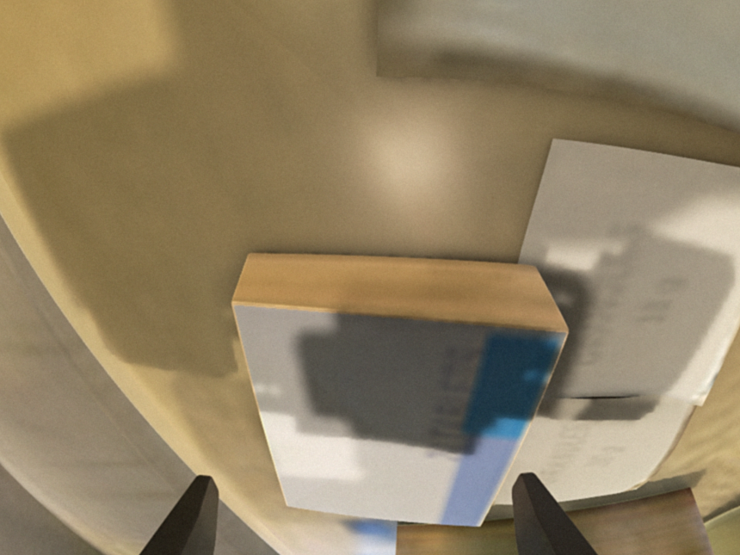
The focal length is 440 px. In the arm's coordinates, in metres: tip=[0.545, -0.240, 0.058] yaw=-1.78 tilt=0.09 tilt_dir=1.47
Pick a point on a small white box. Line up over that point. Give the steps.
Small white box: at (332, 380)
Where the gripper would land: (370, 449)
Error right in the picture ≈ -0.010 m
Error up in the picture ≈ 0.029 m
Picture right, in the arm's axes = (cos(yaw), sin(yaw)) = (cos(-1.78), sin(-1.78)) = (-0.208, -0.978)
Picture up, in the arm's axes = (-sin(yaw), cos(yaw)) = (0.978, -0.208)
Move = error right × picture right + error up × picture up = -0.010 × (-0.208, -0.978) + 0.029 × (0.978, -0.208) = (0.030, 0.004) m
New position = tip + move = (0.545, -0.240) + (0.030, 0.004) = (0.575, -0.236) m
Length of the move = √(0.030² + 0.004²) = 0.030 m
Lined up to begin with (within 0.02 m)? 0.030 ≥ 0.02, so no
